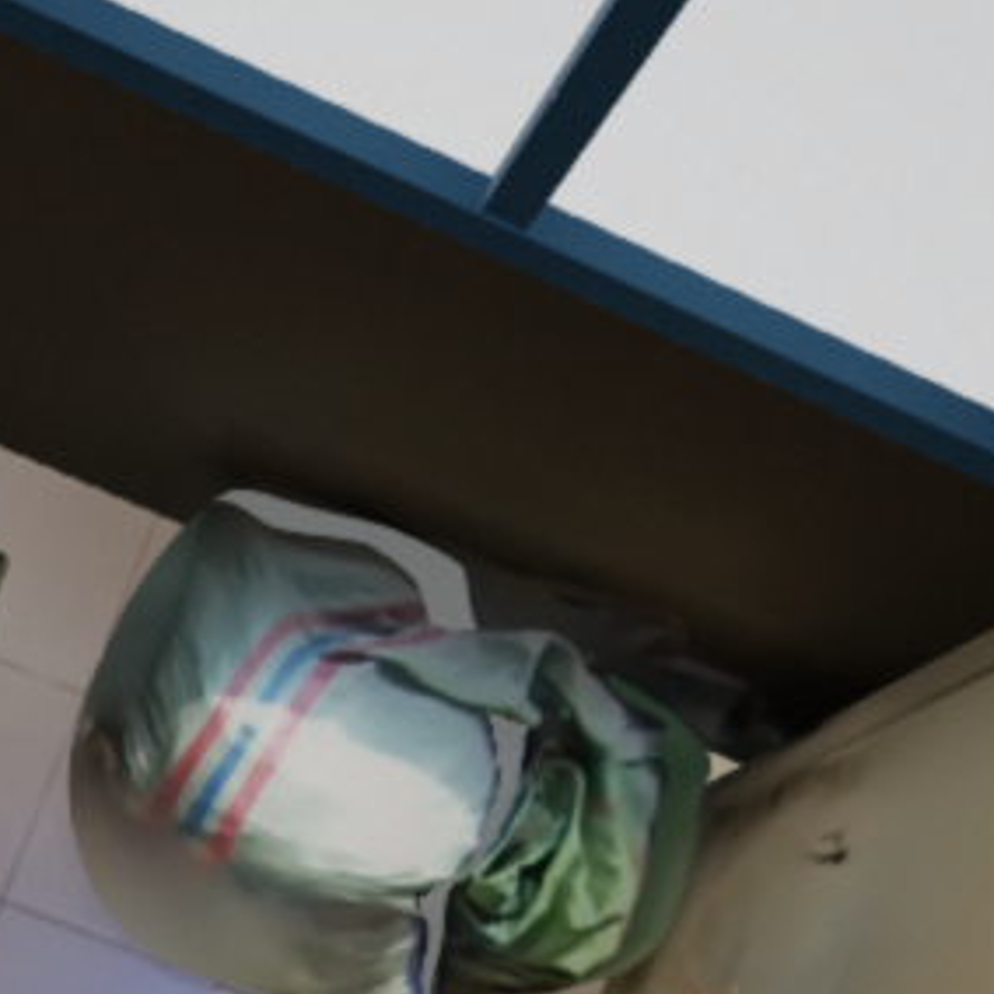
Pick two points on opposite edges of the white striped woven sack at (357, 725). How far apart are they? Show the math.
Actual size ≈ 62.5 cm
Edges: (196, 973), (460, 567)
Apparent size = sqrt((460 - 196)^2 + (973 - 567)^2) = 484 px
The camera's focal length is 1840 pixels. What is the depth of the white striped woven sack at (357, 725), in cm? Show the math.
Distance from the camera = focal length * actual size / apparent size = 1840 * 62.5 / 484 = 237.6 cm
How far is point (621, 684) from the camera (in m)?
2.391
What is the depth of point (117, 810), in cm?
222.7
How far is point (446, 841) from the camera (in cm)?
226.9
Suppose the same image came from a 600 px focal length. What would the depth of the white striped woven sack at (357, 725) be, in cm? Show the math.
Distance from the camera = focal length * actual size / apparent size = 600 * 62.5 / 484 = 77.5 cm
